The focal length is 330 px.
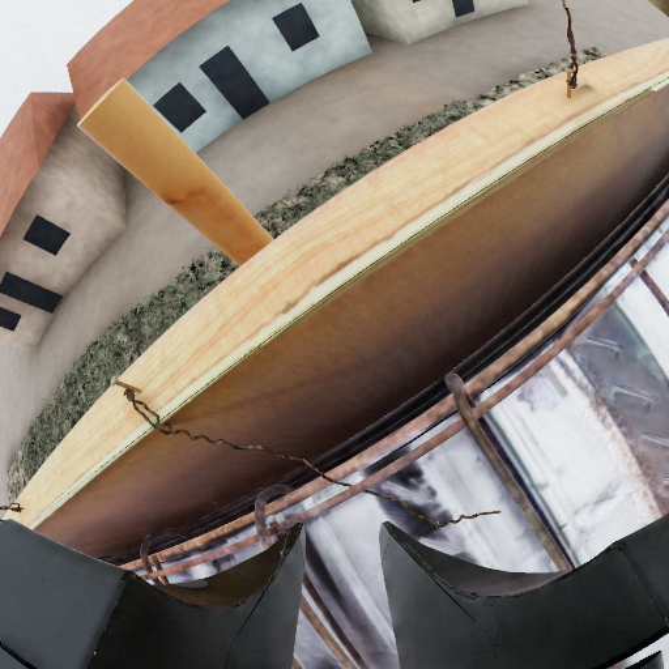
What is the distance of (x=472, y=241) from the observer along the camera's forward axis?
0.497ft

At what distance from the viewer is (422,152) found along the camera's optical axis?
14.1 centimetres

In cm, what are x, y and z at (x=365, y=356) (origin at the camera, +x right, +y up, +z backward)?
(2.0, -1.4, -21.2)

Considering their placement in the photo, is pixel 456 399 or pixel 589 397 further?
pixel 589 397

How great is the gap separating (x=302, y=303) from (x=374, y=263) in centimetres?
3.5

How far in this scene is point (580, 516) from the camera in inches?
6.69

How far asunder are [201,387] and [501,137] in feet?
0.630

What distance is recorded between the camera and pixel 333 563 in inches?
6.99

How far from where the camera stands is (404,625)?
67 millimetres

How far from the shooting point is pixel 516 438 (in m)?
0.196

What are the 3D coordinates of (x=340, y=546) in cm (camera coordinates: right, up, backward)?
(0.4, -13.7, -18.0)

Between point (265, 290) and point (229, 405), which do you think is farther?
point (229, 405)

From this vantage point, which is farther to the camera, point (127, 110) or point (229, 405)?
point (127, 110)

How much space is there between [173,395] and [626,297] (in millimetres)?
293

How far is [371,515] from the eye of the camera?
0.182 m

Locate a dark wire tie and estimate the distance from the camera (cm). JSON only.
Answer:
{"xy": [131, 393], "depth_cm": 15.0}

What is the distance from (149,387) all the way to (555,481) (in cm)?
28.0

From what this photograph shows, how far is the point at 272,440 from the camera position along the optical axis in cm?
28.0
